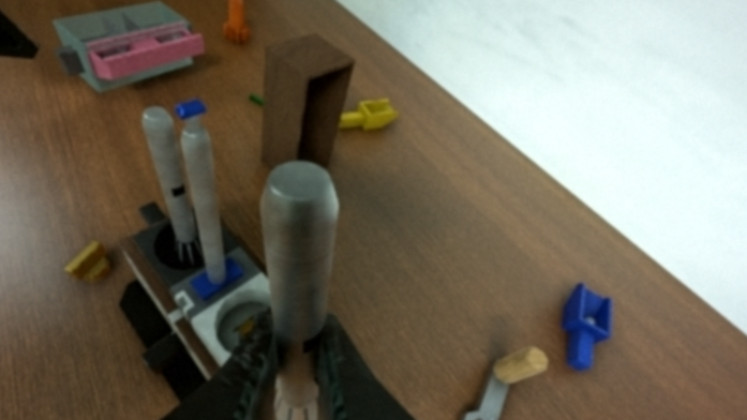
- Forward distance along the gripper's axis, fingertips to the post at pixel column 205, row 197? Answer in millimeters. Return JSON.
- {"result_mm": 57}
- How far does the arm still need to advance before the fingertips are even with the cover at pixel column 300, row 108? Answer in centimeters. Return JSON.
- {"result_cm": 21.8}
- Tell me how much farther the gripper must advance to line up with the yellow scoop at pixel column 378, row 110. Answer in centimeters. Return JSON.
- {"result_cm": 39.9}
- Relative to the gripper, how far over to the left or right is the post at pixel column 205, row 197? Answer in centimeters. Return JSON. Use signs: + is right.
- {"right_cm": -4.1}
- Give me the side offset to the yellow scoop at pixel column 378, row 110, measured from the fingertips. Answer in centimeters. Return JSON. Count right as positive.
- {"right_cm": 8.9}
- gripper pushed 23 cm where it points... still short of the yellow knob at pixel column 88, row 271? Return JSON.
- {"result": false}
